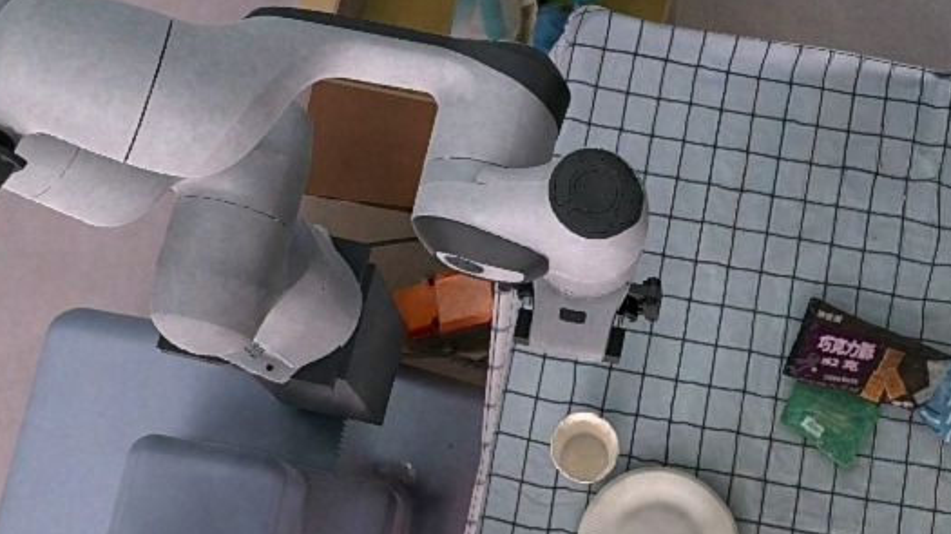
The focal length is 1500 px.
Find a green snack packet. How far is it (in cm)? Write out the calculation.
Location: (841, 435)
Edges: (793, 388), (865, 440)
Size in pixels = √((865 − 793)² + (440 − 388)²) = 89 px
True size ≈ 9.6 cm
Depth = focal length × true size ÷ size in pixels = 1500 × 9.6 ÷ 89 = 161.8 cm
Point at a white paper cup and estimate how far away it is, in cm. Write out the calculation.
Location: (573, 446)
Edges: (554, 431), (615, 462)
Size in pixels = √((615 − 554)² + (462 − 431)²) = 68 px
True size ≈ 7.3 cm
Depth = focal length × true size ÷ size in pixels = 1500 × 7.3 ÷ 68 = 161.0 cm
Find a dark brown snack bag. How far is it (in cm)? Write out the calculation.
Location: (942, 384)
Edges: (871, 400), (898, 335)
Size in pixels = √((898 − 871)² + (400 − 335)²) = 70 px
True size ≈ 8.2 cm
Depth = focal length × true size ÷ size in pixels = 1500 × 8.2 ÷ 70 = 175.7 cm
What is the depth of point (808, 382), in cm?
169.0
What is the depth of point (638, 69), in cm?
179.5
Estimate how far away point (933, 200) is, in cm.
174.5
